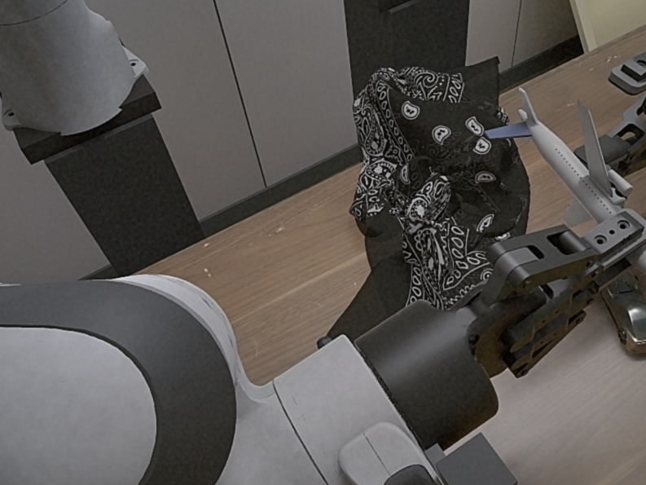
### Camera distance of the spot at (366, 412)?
That's 299 millimeters.

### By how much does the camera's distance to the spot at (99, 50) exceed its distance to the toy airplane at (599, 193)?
361 millimeters behind.

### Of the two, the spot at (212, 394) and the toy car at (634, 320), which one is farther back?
The toy car at (634, 320) is further.

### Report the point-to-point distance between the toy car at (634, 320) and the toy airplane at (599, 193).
Approximately 195 millimeters.

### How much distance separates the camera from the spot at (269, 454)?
The spot at (269, 454) sits about 302 millimeters away.

